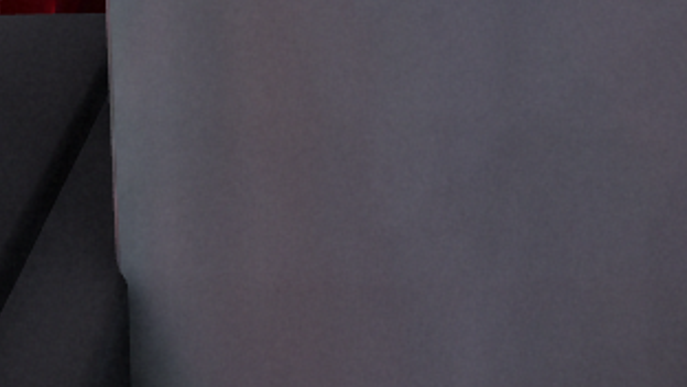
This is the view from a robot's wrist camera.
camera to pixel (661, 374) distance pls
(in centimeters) The depth is 4.0 cm.
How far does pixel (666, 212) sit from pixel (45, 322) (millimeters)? approx 16 mm
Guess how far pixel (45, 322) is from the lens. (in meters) I'd say 0.038 m.
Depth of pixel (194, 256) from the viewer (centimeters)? 4.1 cm or so.
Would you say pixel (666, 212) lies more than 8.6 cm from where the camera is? No
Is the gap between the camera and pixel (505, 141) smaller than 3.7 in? Yes
